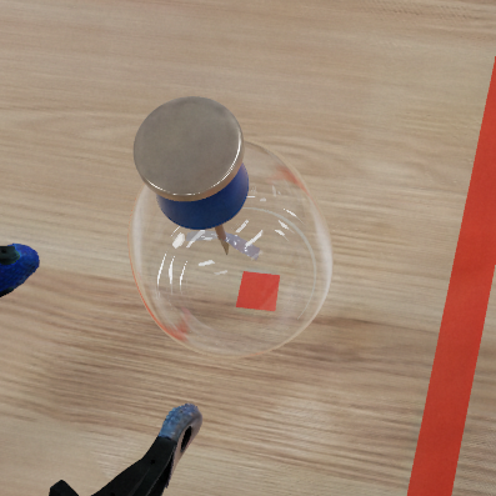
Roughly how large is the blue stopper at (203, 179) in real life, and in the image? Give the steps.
Actual size: about 6.0 cm
Edge pixels: (165, 102), (225, 222)
Apparent size = sqrt((225 - 165)^2 + (222 - 102)^2) = 134 px
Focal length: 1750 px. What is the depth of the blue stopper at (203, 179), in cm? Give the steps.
Depth = focal length * actual size / apparent size = 1750 * 6.0 / 134 = 78.4 cm
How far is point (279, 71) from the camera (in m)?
0.915
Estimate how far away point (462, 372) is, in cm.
83.4
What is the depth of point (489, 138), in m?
0.875
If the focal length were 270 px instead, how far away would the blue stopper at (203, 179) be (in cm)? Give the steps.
Depth = focal length * actual size / apparent size = 270 * 6.0 / 134 = 12.1 cm
